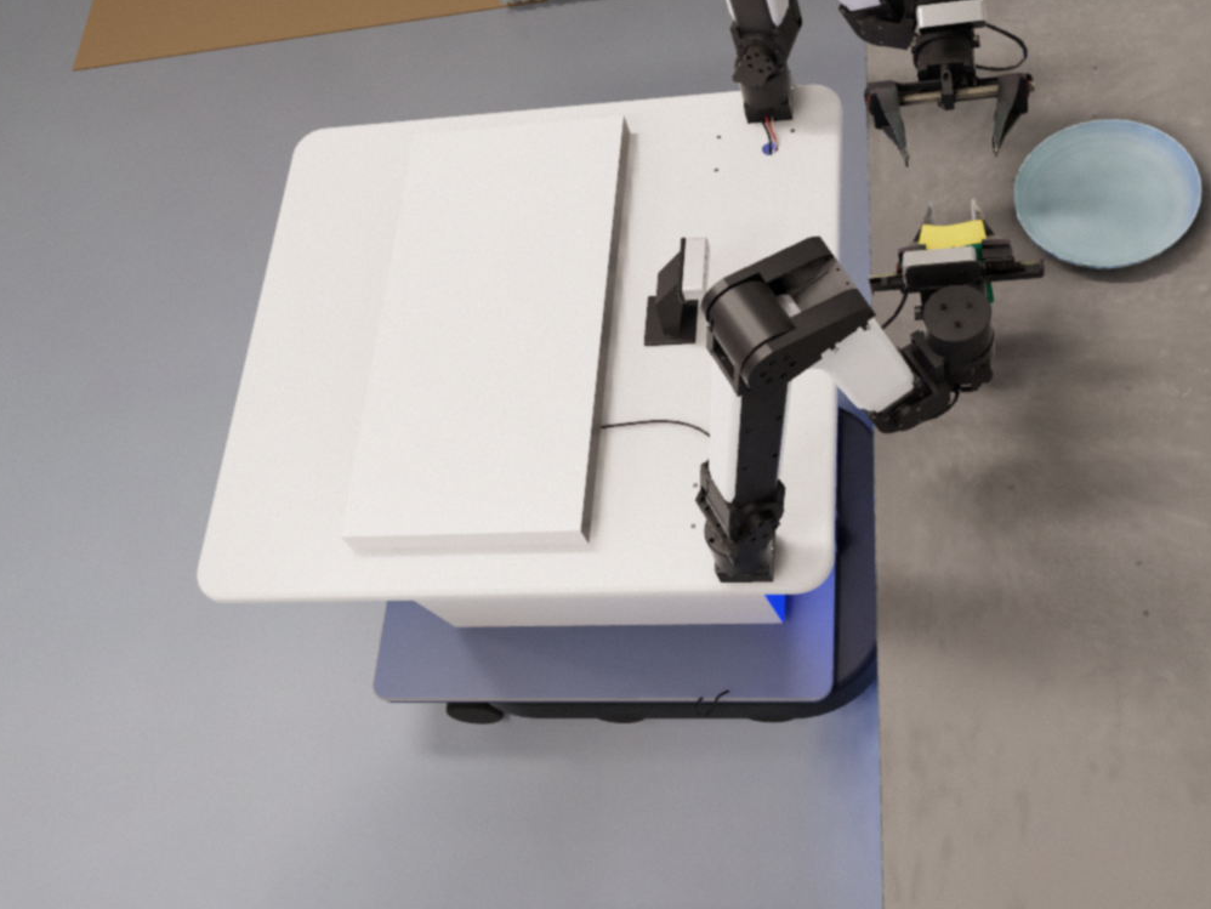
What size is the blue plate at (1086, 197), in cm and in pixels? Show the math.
True span ≈ 19.7 cm
Opposite edges: (1013, 193), (1200, 193)
Span in the image = 1200 - 1013 = 187 px
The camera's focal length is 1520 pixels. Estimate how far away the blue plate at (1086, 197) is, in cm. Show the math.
Distance from the camera = focal length * true span / span in the image = 1520 * 19.7 / 187 = 160.1 cm
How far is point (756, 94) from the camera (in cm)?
179.2
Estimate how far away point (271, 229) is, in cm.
298.7
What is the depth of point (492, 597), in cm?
162.6
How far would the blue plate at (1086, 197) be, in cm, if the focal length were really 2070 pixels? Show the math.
Distance from the camera = focal length * true span / span in the image = 2070 * 19.7 / 187 = 218.1 cm
